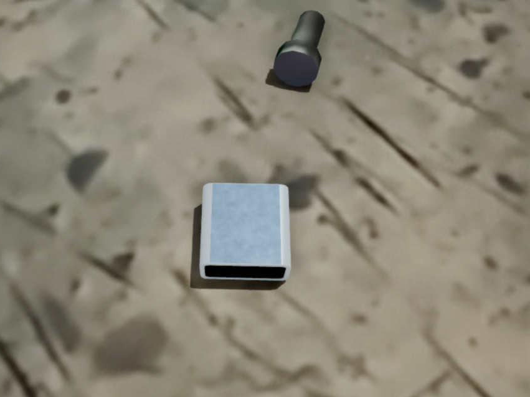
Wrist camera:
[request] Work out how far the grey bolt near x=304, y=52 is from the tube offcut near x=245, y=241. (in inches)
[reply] About 3.2 in.
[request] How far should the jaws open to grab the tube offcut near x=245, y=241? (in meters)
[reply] About 0.029 m.
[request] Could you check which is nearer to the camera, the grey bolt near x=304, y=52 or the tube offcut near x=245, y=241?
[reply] The tube offcut.
